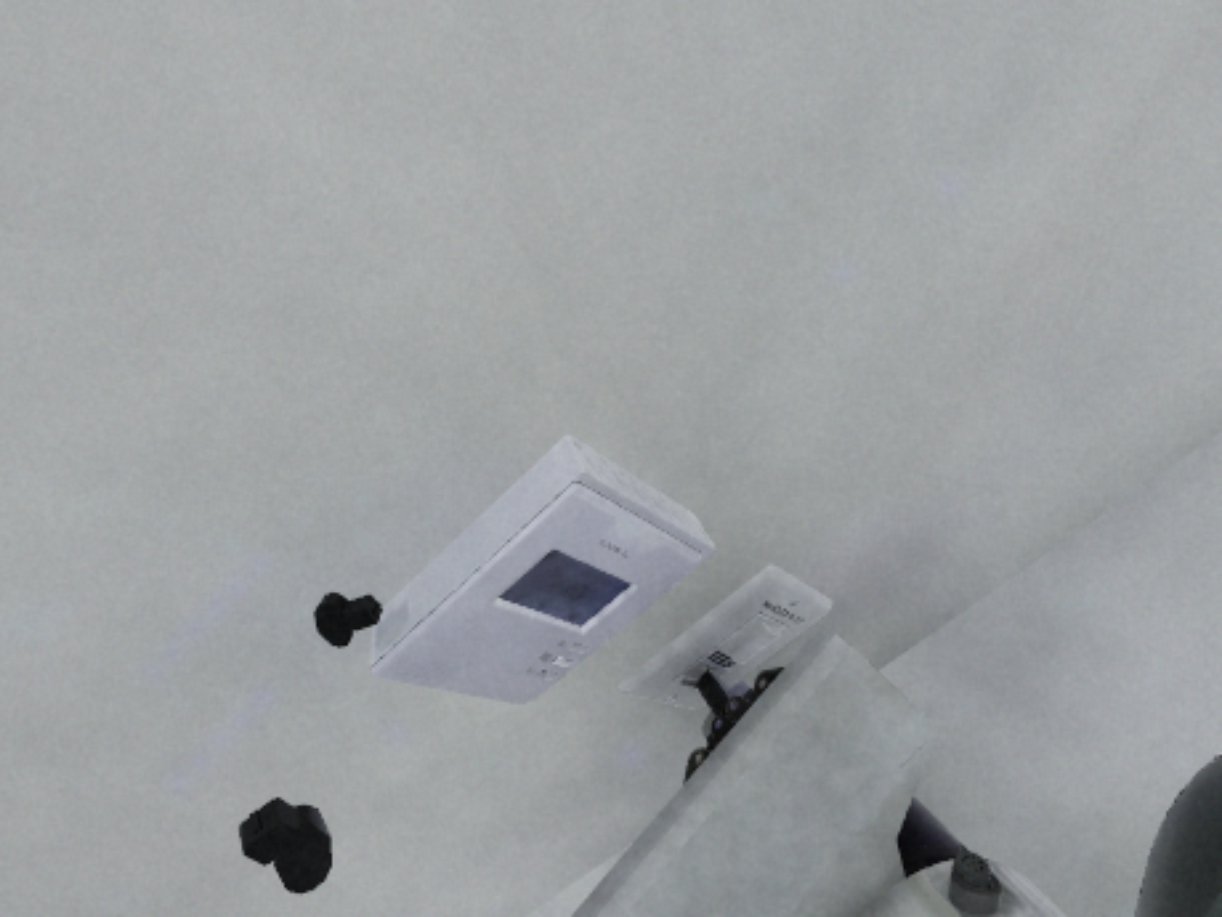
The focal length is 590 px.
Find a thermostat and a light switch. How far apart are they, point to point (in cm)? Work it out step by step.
Thermostat: pixel (519, 572), depth ~ 21.0 cm
Light switch: pixel (792, 610), depth ~ 34.0 cm
Difference across the image ~ 13.5 cm
Depth difference = 34.0 - 21.0 = 13.0 cm
Distance = sqrt(difference across the image**2 + depth difference**2) = sqrt(13.5**2 + 13.0**2) = 18.7 cm
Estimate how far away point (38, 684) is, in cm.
20.0
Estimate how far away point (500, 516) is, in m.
0.212
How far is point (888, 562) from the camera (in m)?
0.356
